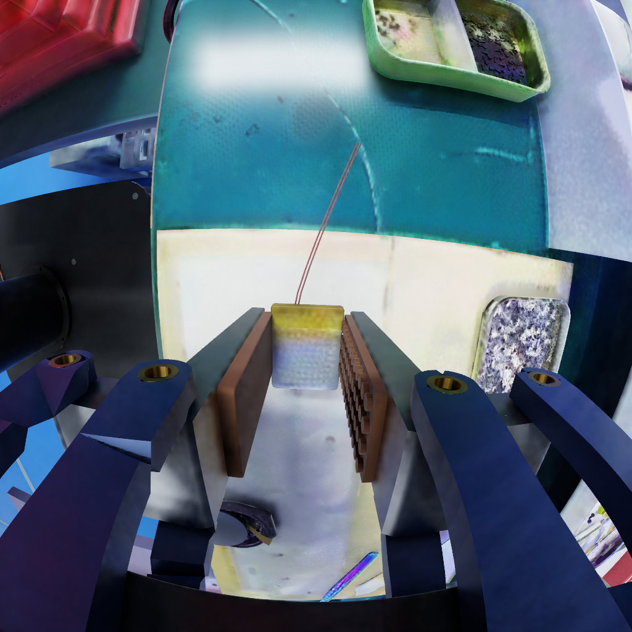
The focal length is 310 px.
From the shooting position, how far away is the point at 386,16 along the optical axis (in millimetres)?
104

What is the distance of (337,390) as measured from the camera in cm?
15.2

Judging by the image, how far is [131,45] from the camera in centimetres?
19.2

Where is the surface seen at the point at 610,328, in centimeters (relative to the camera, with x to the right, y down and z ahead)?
(21.2, 0.9, 15.6)

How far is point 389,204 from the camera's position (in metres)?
0.13

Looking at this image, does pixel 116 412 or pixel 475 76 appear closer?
pixel 116 412

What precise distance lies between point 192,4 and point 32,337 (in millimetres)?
580

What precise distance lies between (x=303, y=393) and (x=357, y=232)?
0.266 ft

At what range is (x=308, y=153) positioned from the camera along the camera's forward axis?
4.97 inches

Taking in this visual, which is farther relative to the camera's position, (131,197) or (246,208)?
(131,197)

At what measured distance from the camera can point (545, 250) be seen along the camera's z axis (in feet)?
0.46

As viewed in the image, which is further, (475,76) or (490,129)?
(490,129)

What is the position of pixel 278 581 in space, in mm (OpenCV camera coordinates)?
(-33, 232, 204)

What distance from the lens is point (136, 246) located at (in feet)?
1.58

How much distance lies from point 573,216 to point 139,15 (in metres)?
0.41

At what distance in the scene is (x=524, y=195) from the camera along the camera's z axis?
132 millimetres

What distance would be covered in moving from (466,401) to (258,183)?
12.5 centimetres
